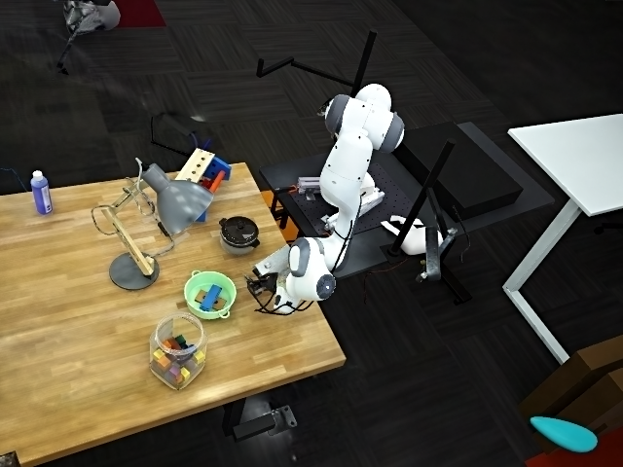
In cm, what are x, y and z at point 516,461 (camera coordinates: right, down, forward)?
(89.1, 99.3, 239.3)

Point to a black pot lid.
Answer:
(230,230)

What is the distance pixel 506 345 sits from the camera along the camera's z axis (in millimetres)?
2805

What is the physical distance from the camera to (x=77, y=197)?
73.97 inches

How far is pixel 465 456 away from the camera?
7.741ft

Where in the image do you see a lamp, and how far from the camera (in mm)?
[189,201], 1341 mm

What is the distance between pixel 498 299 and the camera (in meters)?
3.008

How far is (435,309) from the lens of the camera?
2.865 m

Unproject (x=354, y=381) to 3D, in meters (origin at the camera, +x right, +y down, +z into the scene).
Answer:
(0.196, 0.671, 2.488)

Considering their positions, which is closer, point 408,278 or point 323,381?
point 323,381

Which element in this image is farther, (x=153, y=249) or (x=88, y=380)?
(x=153, y=249)

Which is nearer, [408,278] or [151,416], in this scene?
[151,416]

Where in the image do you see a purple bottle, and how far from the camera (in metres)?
[40, 187], 1.709 metres

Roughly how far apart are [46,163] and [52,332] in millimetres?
1736

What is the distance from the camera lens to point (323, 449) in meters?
2.253

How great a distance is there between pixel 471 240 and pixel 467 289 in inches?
15.26

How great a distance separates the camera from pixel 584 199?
8.146 ft

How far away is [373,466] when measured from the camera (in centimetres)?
224.8

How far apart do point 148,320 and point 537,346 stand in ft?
6.820

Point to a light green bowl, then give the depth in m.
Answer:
(204, 281), 1.735 m

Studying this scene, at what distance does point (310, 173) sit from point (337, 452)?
45.10 inches
